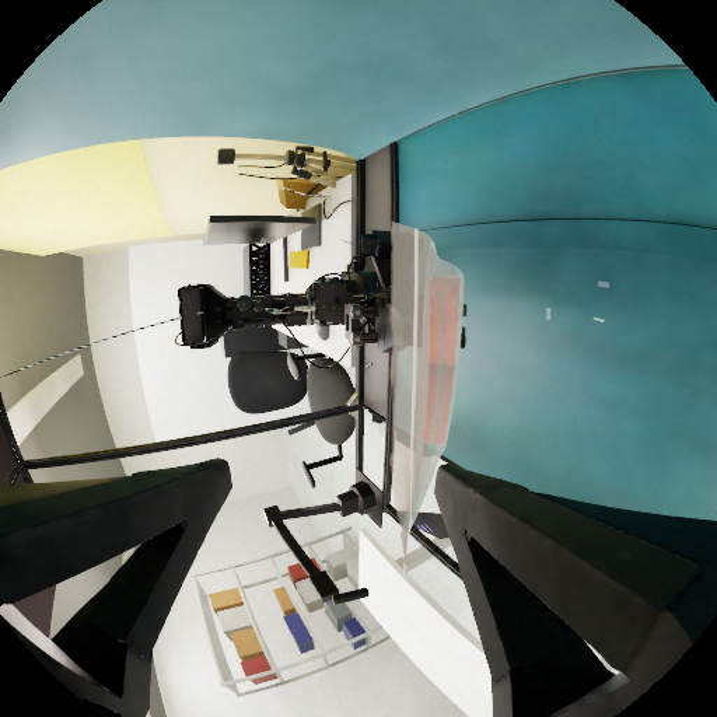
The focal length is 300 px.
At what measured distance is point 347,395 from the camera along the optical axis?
1.591m

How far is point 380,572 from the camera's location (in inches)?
40.66

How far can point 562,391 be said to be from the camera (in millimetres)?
376

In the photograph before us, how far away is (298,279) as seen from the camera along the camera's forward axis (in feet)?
4.049

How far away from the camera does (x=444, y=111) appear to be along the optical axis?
430mm

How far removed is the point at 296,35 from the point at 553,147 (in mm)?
399

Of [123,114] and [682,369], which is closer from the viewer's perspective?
[682,369]

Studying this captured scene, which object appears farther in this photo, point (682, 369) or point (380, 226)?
point (380, 226)

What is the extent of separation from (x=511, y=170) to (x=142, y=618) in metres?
0.573

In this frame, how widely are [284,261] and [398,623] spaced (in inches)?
67.81

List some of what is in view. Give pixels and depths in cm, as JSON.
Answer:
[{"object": "grey rectangular panel", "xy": [314, 240], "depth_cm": 102.5}, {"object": "clear zip bag", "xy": [425, 314], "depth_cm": 10.6}]

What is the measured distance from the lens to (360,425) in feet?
3.020

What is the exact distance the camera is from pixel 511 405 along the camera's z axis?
1.509 feet

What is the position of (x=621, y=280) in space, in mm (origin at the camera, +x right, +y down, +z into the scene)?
(336, -99, 276)

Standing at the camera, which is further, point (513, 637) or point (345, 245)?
point (345, 245)

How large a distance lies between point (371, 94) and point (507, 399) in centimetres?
60.0

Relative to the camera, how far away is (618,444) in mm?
297

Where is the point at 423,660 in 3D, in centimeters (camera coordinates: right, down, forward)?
(27.9, 129.1, 81.6)
